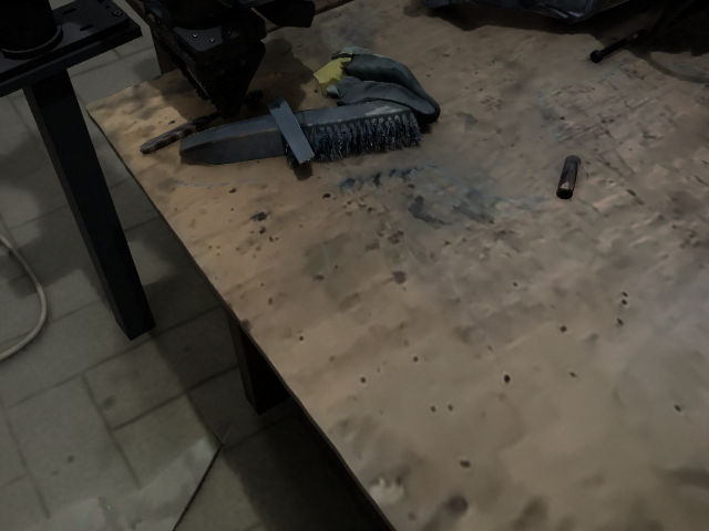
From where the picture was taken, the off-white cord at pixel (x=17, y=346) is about 1.232 m away.
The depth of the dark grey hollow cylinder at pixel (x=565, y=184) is 0.724 m.
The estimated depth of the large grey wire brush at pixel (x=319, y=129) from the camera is 0.769 m.
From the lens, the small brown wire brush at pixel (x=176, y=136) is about 0.792 m away.
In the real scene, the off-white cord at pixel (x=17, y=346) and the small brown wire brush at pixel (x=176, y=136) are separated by 0.589 m, point to point.
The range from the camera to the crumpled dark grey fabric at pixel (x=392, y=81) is 0.812 m.
